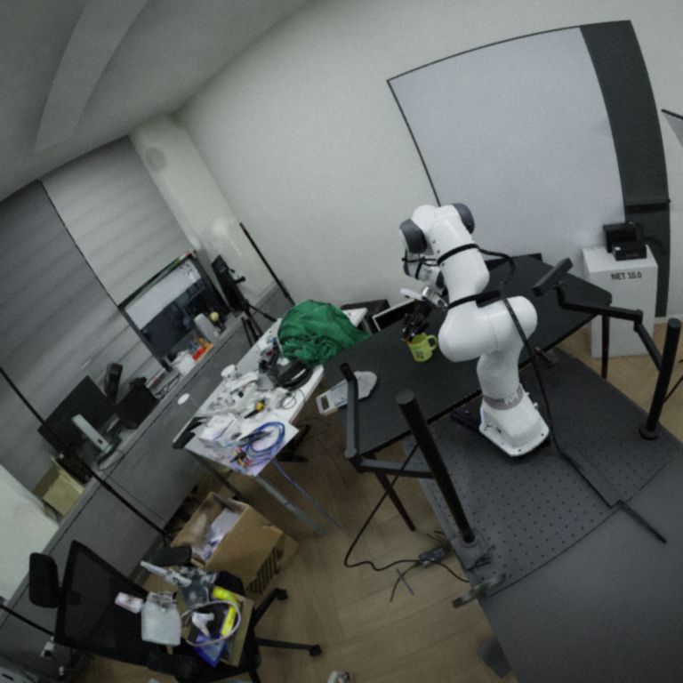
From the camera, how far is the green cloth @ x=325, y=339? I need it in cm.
182
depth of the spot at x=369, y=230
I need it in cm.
243
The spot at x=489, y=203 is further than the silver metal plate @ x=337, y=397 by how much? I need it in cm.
41
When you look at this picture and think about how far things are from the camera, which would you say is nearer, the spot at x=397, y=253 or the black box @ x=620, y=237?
black box @ x=620, y=237
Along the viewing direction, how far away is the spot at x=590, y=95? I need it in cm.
116
